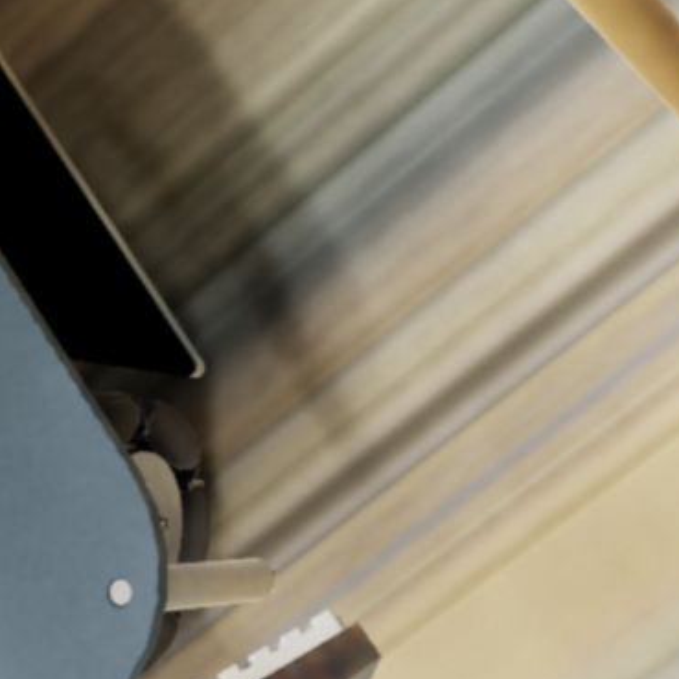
Depth estimate for the surface at (506, 611), please. Measure in meters.

1.25

From the camera, how far is the surface at (65, 391) (meters)?

1.08

What is the distance between the camera and the surface at (508, 621) (meters)?

1.25

How far back from the lens is the surface at (374, 184) (meters)?

1.29

How far is the surface at (586, 497) from me, looking through this camera (meters)?

1.23

From the camera, how far is the surface at (422, 115) (meters)?

1.28

Distance of the surface at (578, 127) from the lens (meters)?

1.24

